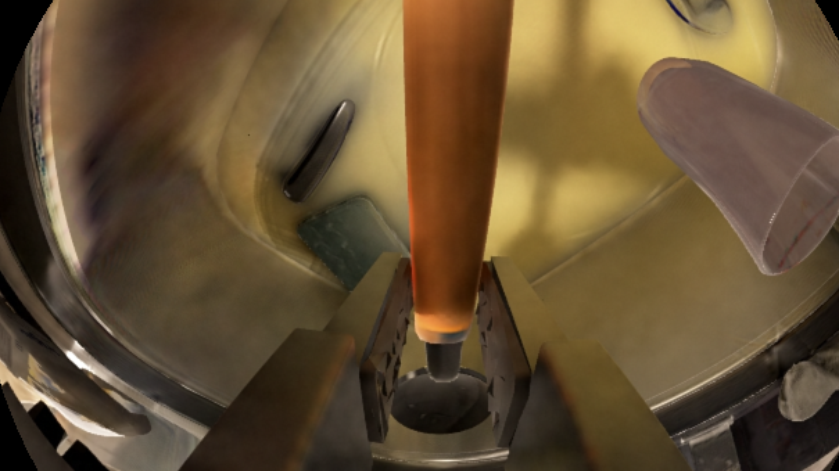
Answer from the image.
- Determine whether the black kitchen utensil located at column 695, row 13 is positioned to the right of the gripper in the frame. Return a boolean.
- true
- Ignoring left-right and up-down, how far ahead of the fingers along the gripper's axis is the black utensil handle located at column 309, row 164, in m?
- 0.126 m
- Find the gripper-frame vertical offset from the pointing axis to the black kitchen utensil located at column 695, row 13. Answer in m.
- 0.130 m up
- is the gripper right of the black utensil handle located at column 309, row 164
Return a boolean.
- true
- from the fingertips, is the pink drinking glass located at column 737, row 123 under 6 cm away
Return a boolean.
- false
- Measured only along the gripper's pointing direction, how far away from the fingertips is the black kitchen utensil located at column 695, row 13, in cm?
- 7.7 cm
